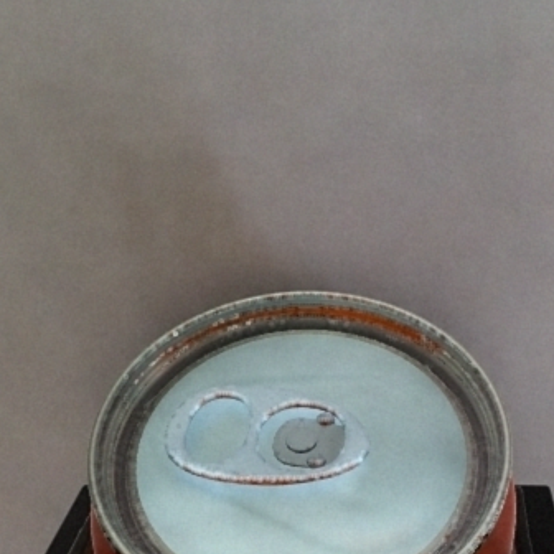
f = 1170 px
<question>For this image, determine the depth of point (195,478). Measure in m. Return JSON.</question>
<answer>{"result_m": 0.147}</answer>
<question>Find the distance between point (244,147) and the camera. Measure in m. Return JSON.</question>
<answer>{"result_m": 0.190}</answer>
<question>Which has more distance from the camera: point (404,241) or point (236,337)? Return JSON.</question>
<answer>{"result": "point (404,241)"}</answer>
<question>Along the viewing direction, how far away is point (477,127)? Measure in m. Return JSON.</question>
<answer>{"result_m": 0.186}</answer>
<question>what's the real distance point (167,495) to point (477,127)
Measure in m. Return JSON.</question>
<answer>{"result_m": 0.079}</answer>
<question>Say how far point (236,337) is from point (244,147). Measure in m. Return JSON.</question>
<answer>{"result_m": 0.038}</answer>
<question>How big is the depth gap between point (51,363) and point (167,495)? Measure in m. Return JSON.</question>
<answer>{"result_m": 0.073}</answer>
